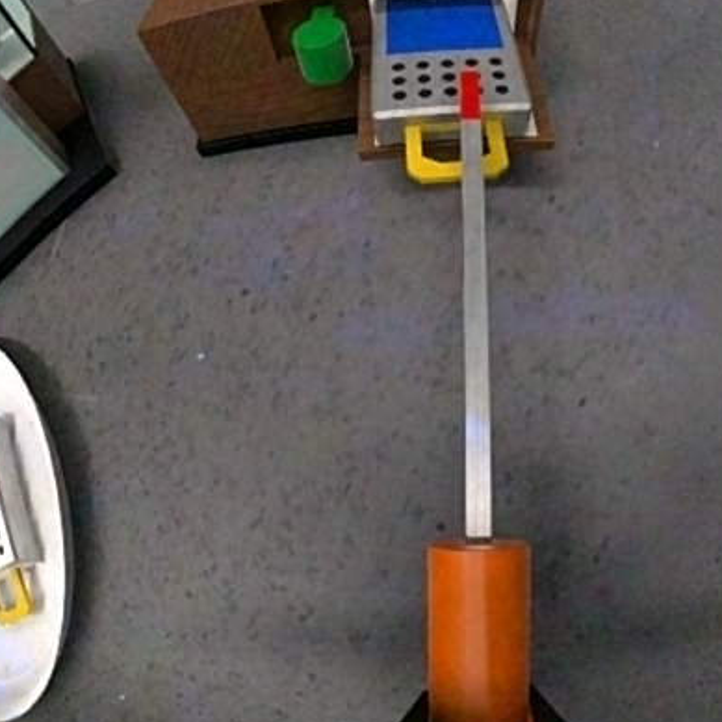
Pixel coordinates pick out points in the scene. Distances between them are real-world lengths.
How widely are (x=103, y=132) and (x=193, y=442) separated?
0.195 metres

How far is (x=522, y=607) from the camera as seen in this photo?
8.1 cm

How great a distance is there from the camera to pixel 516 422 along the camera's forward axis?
170 mm

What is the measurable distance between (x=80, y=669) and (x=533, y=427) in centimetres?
21.9

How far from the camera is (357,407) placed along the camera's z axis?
0.182 metres

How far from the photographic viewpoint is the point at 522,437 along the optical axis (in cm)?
16.8

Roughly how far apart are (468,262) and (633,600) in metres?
0.135

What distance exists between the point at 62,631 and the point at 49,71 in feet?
0.872

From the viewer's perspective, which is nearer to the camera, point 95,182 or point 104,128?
point 95,182

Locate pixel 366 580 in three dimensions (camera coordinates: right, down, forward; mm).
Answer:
(0, 76, 165)

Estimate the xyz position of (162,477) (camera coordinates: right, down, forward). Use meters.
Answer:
(-0.080, 0.046, 0.188)

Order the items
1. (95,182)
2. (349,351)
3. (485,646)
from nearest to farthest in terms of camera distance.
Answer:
(485,646) → (349,351) → (95,182)

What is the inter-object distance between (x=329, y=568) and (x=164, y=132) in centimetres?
22.7

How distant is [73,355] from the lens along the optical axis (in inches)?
8.32

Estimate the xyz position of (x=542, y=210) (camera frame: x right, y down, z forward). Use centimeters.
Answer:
(7.3, -6.2, 19.0)

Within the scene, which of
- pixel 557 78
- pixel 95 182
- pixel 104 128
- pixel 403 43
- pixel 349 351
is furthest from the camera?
pixel 104 128

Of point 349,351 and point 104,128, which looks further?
point 104,128

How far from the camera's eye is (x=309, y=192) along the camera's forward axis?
8.30 inches

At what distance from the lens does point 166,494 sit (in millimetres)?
186

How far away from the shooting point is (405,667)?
154 millimetres

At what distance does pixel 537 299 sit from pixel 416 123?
80 mm

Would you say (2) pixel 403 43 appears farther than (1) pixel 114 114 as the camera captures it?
No

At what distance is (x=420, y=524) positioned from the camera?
167 mm
